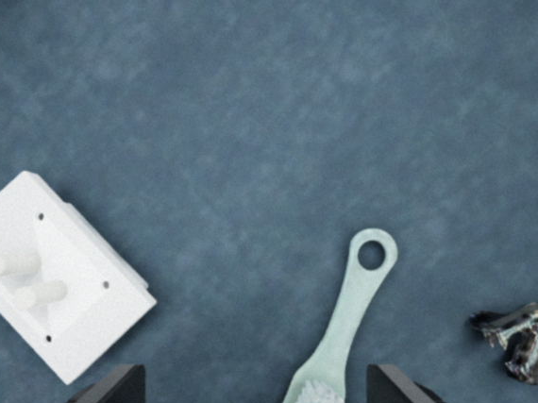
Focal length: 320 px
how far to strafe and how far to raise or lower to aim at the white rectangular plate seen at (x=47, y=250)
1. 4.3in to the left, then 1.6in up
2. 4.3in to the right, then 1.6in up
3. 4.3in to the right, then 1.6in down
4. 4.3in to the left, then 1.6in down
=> 1
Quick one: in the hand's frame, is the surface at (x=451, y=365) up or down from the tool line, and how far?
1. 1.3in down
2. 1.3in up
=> 1
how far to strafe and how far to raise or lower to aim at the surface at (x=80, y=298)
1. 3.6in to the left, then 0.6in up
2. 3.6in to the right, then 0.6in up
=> 1
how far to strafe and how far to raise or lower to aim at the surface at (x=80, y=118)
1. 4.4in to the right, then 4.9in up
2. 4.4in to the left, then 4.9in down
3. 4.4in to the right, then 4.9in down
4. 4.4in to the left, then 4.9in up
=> 4
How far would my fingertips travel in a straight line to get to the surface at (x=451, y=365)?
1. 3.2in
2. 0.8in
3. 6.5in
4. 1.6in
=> 3
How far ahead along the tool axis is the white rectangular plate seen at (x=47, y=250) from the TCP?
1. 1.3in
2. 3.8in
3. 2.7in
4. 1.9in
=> 3
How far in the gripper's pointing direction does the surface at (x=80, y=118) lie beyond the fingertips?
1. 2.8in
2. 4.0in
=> 2
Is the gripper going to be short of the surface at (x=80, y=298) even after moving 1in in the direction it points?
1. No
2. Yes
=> 2
